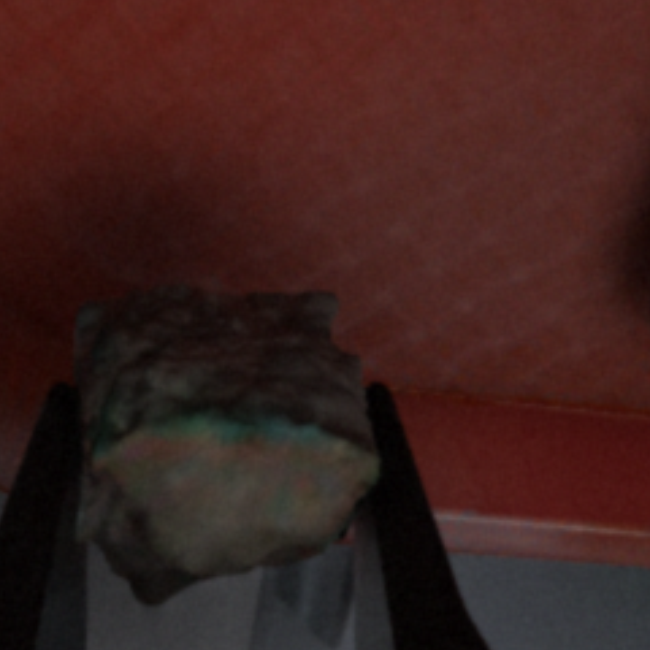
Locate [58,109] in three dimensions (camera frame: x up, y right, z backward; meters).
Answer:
(0.027, -0.033, -0.164)

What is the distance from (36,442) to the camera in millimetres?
128

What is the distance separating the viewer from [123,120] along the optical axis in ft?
0.54

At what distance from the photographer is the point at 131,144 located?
0.17 meters

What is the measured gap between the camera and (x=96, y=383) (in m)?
0.13

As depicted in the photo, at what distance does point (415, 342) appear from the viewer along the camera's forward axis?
7.42 inches

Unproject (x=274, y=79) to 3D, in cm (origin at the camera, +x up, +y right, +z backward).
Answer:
(3.0, -0.6, -16.1)

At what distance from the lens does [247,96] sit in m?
0.16

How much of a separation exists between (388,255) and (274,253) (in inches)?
0.60

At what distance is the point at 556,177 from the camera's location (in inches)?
6.72

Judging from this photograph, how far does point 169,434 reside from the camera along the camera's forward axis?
12.2 centimetres

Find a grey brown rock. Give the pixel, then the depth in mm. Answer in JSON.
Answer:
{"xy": [166, 469], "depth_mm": 123}

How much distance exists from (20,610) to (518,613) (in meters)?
0.24
